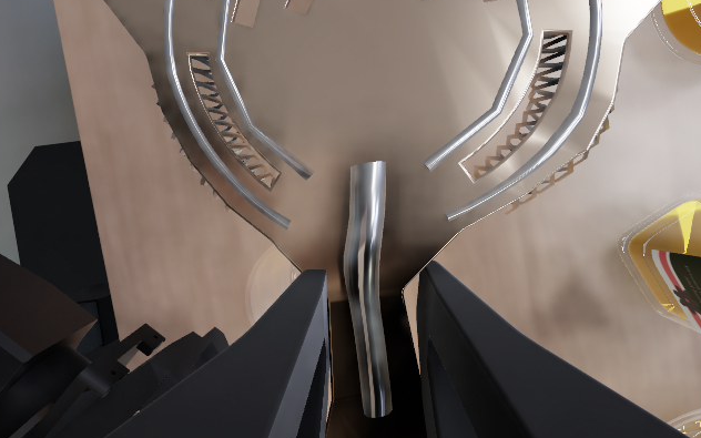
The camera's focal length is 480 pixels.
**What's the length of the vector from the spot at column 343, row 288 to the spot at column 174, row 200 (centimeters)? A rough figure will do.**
25 cm

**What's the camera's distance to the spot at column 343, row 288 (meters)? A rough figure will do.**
0.08 m

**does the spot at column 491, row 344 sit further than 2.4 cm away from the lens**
yes

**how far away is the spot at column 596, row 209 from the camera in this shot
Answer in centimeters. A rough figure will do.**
30 cm

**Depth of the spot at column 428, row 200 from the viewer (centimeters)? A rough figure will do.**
8 cm

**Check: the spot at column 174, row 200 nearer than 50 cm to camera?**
yes

